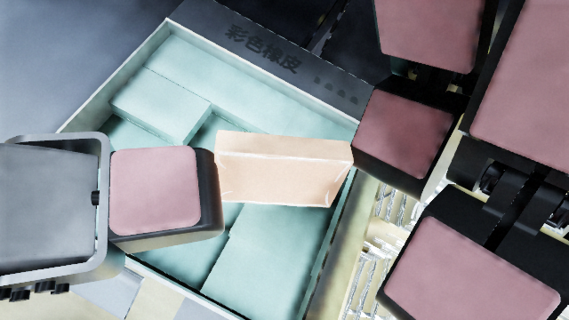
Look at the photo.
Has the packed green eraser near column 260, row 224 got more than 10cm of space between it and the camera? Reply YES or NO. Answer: YES
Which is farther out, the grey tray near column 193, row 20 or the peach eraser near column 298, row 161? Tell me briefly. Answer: Looks like the grey tray.
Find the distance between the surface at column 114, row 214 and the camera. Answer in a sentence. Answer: The surface at column 114, row 214 sits about 7.0cm away.
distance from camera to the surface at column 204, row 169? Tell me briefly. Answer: About 8.4cm.
